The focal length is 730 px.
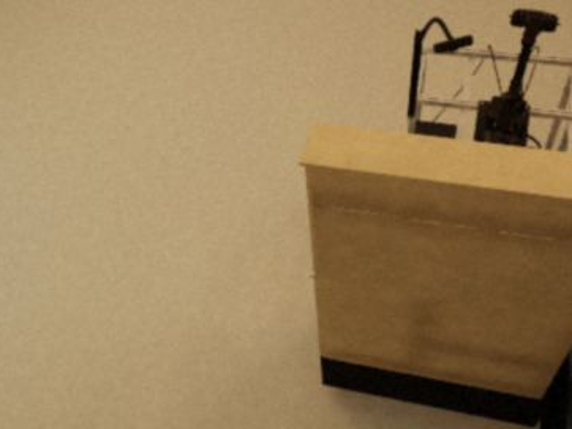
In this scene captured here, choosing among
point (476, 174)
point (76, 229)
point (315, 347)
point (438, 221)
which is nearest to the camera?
point (476, 174)

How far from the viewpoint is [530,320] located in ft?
5.658

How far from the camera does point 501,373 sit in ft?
6.480

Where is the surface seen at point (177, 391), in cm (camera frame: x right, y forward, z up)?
(-35.6, 236.8, -58.5)

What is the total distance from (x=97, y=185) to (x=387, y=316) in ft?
4.946

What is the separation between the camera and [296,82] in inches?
124.57

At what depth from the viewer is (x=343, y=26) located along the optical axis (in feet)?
10.993

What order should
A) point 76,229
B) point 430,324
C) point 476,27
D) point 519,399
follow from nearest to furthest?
point 430,324 → point 519,399 → point 76,229 → point 476,27

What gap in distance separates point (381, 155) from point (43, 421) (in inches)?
60.91

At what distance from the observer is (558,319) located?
169.0cm

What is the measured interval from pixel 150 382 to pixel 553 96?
1933 millimetres

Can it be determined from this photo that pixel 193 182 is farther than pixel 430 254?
Yes

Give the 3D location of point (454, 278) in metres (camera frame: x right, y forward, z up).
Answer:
(0.377, 1.654, -0.144)

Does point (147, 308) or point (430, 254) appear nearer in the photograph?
point (430, 254)

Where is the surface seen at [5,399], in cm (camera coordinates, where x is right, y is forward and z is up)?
(-94.3, 239.5, -62.4)

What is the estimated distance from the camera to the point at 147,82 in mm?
3238

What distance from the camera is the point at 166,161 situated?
9.711ft

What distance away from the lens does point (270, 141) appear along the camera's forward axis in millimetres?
2981

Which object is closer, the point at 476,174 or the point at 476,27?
the point at 476,174

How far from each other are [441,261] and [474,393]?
0.693m

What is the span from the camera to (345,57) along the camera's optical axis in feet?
10.599

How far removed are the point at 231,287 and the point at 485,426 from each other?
3.157 ft

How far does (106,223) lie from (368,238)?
4.852 feet
